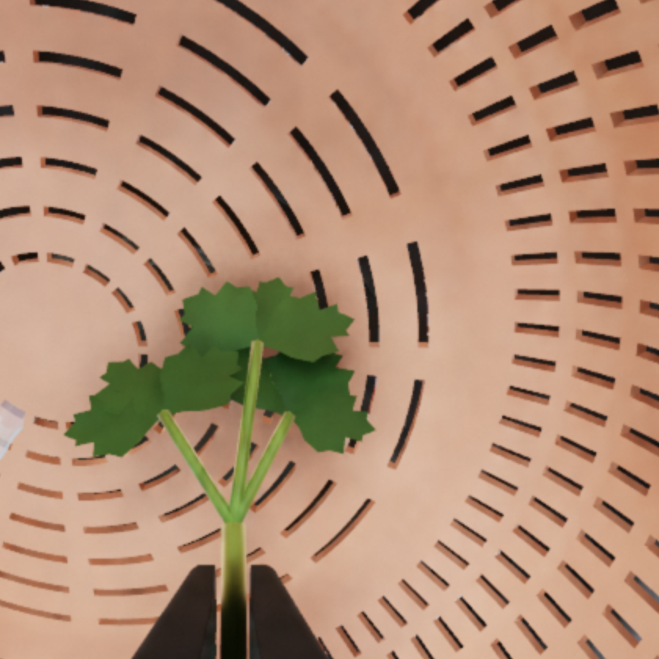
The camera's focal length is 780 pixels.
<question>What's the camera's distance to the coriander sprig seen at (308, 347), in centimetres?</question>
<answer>It's about 13.1 cm away.</answer>
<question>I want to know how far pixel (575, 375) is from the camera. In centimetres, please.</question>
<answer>Its depth is about 14.7 cm.</answer>
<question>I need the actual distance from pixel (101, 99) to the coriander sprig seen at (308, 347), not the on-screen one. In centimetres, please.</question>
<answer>Estimated: 5.7 cm.</answer>
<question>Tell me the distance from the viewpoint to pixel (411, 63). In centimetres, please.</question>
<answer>The camera is 13.1 cm from pixel (411, 63).</answer>
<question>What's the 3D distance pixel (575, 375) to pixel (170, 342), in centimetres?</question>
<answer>Just about 7.6 cm.</answer>
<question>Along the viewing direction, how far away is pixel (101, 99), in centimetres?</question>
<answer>13.5 cm.</answer>
